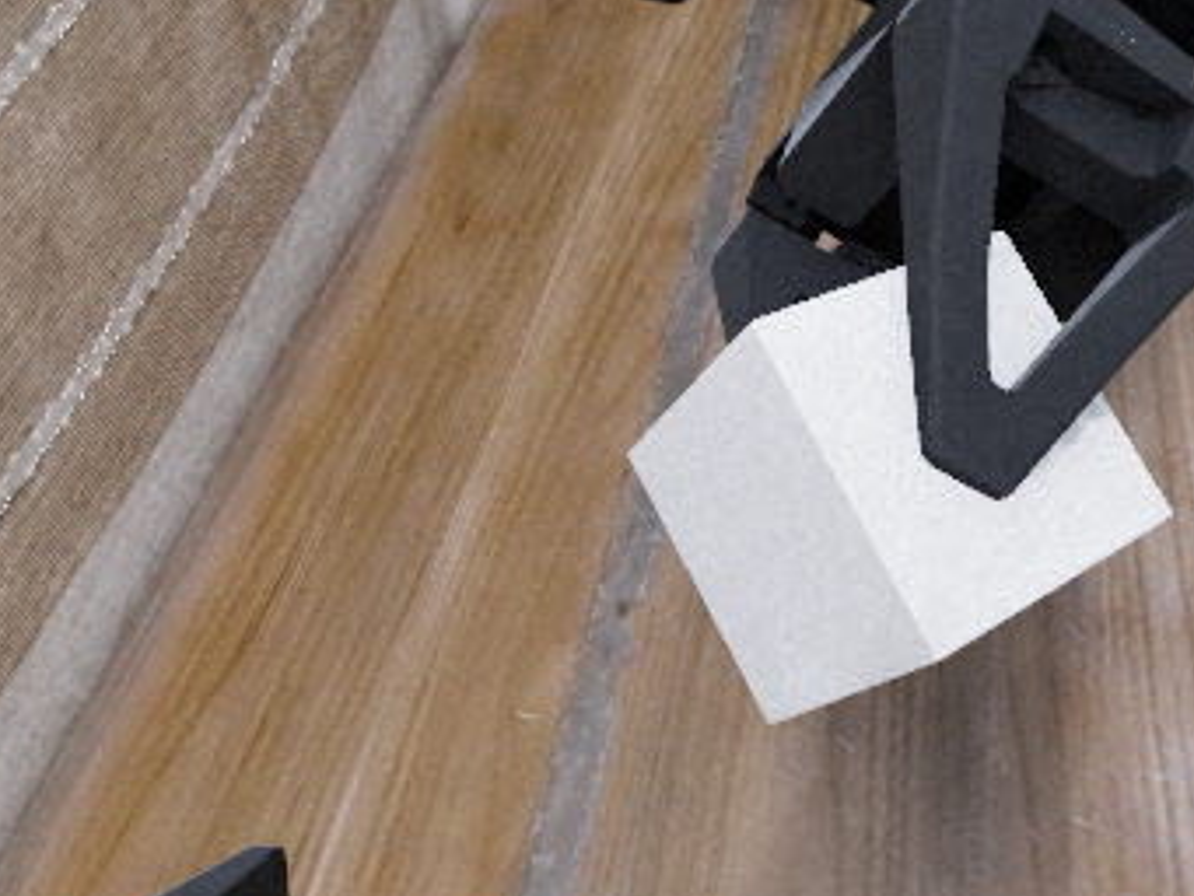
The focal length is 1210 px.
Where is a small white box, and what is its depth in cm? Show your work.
Location: (779, 484)
Edge pixels: (788, 308), (979, 634)
Size in pixels = √((979 - 788)² + (634 - 308)²) = 378 px
True size ≈ 5.3 cm
Distance = focal length · true size / size in pixels = 1210 · 5.3 / 378 = 17.0 cm
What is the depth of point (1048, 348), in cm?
18.6
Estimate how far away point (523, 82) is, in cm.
83.7
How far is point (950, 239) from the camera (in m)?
0.178
